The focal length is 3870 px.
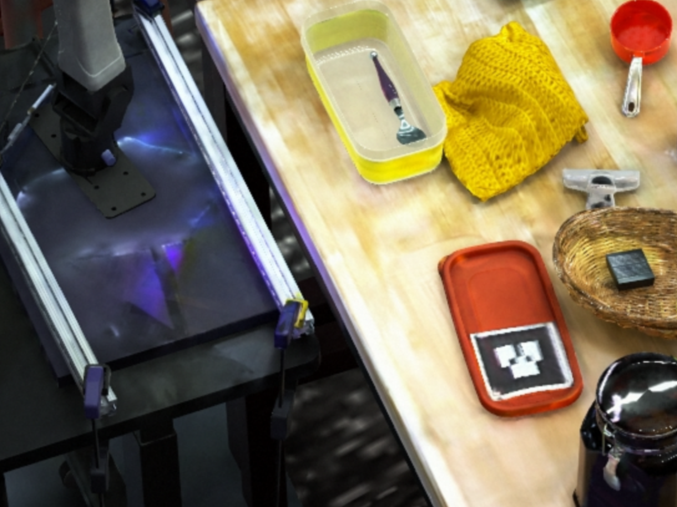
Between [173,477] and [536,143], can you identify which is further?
[173,477]

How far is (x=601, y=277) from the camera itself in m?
4.296

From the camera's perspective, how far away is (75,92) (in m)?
4.491

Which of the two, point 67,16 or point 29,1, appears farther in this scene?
point 29,1

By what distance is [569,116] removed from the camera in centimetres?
442.3

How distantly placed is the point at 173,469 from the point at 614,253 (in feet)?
2.662

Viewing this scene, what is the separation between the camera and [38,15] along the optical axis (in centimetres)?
533.4

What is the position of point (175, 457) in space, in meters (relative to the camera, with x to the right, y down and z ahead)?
(-0.205, 0.256, 4.847)

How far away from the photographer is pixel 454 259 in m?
4.337

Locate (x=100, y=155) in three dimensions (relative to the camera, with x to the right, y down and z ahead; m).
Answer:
(-0.280, -0.116, 4.543)

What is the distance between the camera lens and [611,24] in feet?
14.858

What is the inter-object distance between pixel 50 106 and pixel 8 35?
2.414ft

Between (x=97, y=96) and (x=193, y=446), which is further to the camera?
(x=193, y=446)

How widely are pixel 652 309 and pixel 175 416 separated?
0.555 m

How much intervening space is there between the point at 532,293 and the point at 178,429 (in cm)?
122.2

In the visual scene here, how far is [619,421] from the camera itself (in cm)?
397.3

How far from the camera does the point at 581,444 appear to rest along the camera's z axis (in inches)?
159.03
